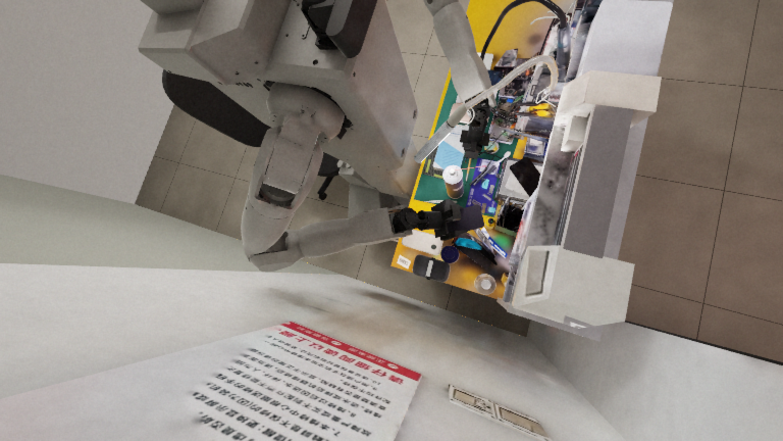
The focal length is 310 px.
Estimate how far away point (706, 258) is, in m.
1.568
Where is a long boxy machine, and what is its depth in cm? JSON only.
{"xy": [552, 257], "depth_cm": 61.7}
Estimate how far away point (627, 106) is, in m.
0.633
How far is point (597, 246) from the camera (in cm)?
59.4
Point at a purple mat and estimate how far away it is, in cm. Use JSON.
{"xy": [473, 191], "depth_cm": 117.6}
